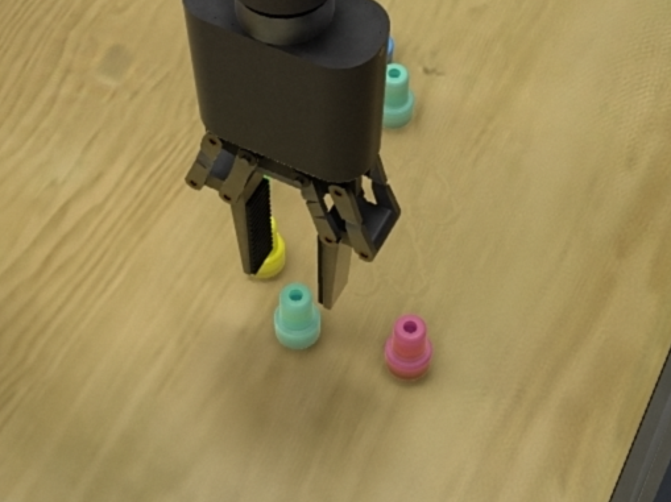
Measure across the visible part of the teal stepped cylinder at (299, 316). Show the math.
Actual span ≈ 2.6 cm
Opposite edges: (274, 316), (320, 316)
Apparent span = 320 - 274 = 46 px
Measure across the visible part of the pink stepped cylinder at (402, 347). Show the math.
Actual span ≈ 2.6 cm
Opposite edges: (385, 347), (432, 347)
Apparent span = 432 - 385 = 47 px
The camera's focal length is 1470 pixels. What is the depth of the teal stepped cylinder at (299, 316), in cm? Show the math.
Distance = focal length × actual span / apparent span = 1470 × 2.6 / 46 = 83.1 cm
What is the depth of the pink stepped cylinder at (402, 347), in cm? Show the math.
Distance = focal length × actual span / apparent span = 1470 × 2.6 / 47 = 81.3 cm
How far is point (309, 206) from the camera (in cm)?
70.5
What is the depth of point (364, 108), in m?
0.633
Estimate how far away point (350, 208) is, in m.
0.690
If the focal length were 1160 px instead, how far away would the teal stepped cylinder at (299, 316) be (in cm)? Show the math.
Distance = focal length × actual span / apparent span = 1160 × 2.6 / 46 = 65.6 cm
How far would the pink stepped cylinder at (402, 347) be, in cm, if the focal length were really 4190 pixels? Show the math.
Distance = focal length × actual span / apparent span = 4190 × 2.6 / 47 = 231.8 cm
